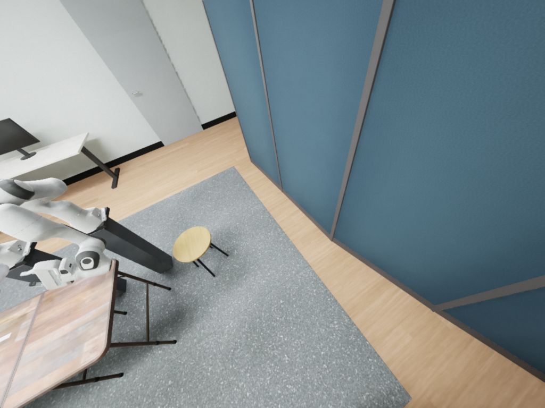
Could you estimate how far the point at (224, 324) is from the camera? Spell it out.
One thousand four hundred fifty-one millimetres
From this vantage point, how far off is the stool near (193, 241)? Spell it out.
One thousand four hundred ninety-three millimetres
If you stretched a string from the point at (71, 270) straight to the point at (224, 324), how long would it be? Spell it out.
One thousand one hundred millimetres
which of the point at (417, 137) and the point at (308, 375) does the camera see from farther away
The point at (308, 375)
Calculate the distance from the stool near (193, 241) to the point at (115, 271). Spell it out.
Five hundred twenty millimetres
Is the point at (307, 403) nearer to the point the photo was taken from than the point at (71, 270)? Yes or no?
No
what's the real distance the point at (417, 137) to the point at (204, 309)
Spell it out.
One thousand nine hundred thirty-five millimetres
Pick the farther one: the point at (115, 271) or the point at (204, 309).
The point at (204, 309)
